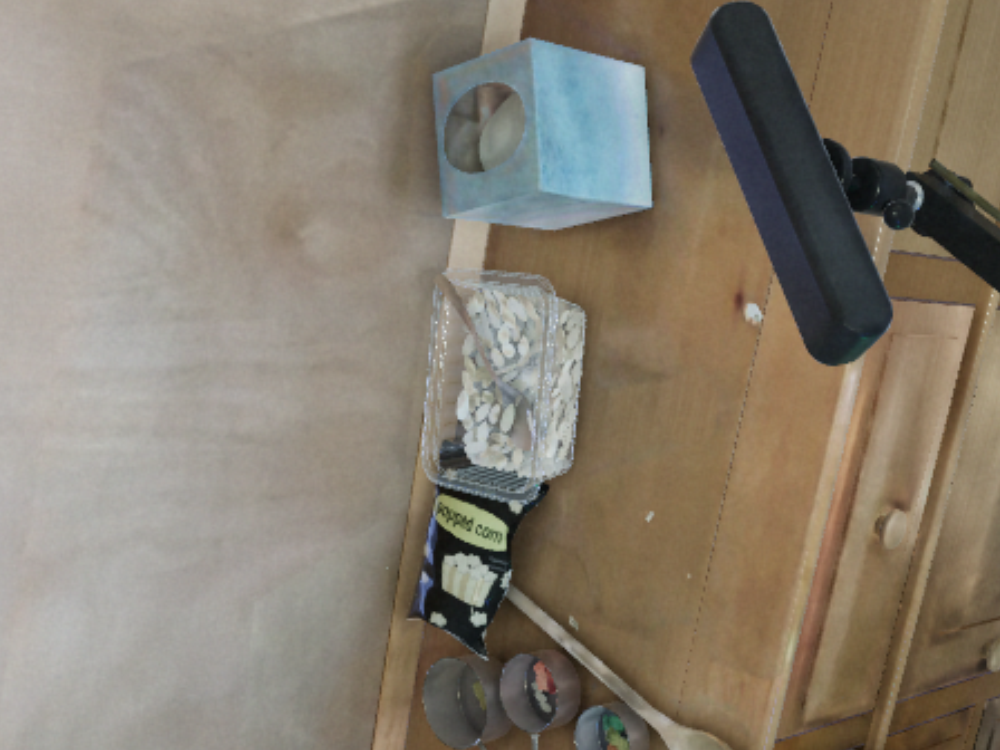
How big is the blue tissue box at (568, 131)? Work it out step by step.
Physical size ≈ 16.7 cm
Opposite edges: (437, 140), (647, 127)
Apparent size = √((647 - 437)² + (140 - 127)²) = 210 px
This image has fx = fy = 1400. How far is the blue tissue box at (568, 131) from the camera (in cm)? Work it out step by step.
Depth = focal length × physical size / apparent size = 1400 × 16.7 / 210 = 111.3 cm
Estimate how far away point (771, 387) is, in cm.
106.1
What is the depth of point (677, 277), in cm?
111.4
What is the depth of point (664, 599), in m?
1.149
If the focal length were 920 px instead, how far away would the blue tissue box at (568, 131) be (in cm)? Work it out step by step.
Depth = focal length × physical size / apparent size = 920 × 16.7 / 210 = 73.2 cm
